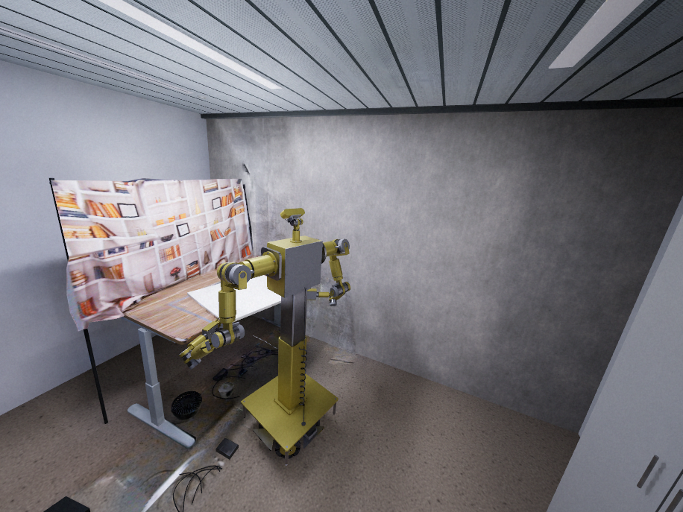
the spot at pixel (x=312, y=317) depth estimate ... 9.7 ft.
the spot at pixel (x=115, y=334) distance from lens ... 8.0 ft.
the fan located at (x=185, y=407) distance from lens ... 6.4 ft.
distance from the spot at pixel (x=212, y=234) to the fan located at (x=185, y=407) ... 4.7 ft.
distance from camera to the spot at pixel (x=212, y=234) ... 7.9 ft.
